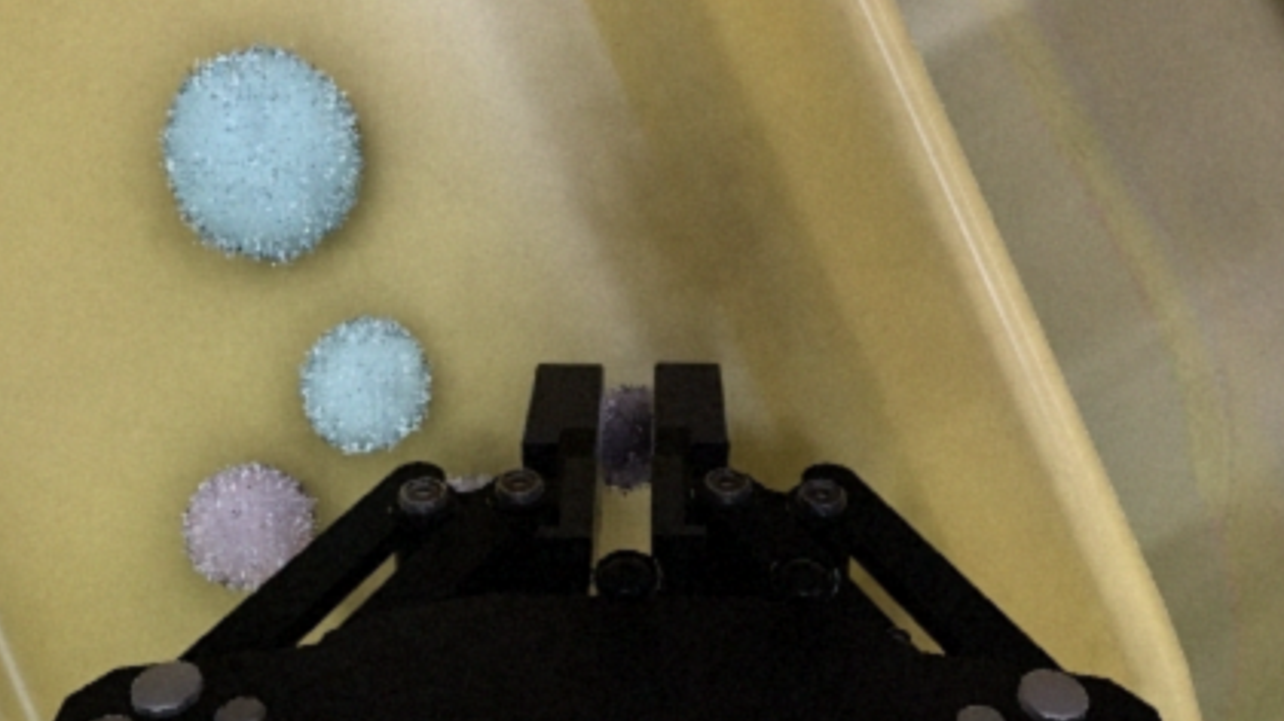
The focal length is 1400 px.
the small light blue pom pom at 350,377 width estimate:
1.8 centimetres
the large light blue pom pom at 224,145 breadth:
2.6 centimetres
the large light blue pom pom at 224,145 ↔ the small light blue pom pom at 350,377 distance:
3.5 centimetres
